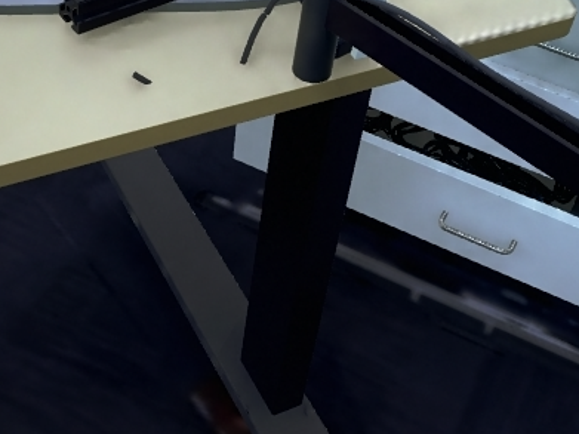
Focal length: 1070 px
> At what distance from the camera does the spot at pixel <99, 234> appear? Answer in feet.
5.4 feet
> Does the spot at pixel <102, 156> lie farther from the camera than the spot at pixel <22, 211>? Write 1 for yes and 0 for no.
0
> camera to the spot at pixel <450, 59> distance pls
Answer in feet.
2.0 feet
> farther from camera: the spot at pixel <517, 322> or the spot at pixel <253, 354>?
the spot at pixel <517, 322>
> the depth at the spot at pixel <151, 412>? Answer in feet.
4.7 feet
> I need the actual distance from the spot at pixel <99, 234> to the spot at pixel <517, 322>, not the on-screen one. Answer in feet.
2.1 feet
